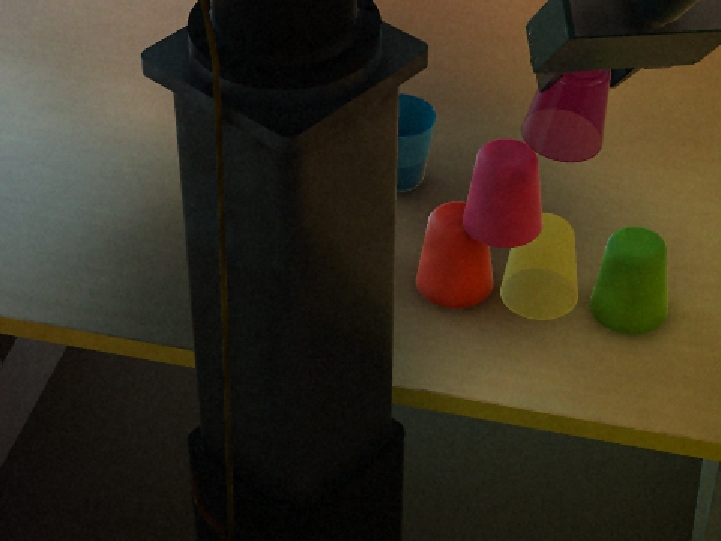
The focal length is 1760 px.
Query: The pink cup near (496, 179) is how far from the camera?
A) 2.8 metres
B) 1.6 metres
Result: B) 1.6 metres
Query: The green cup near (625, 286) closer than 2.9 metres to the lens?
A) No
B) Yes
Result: B) Yes
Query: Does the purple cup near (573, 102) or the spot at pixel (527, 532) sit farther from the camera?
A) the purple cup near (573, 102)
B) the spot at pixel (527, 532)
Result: B) the spot at pixel (527, 532)
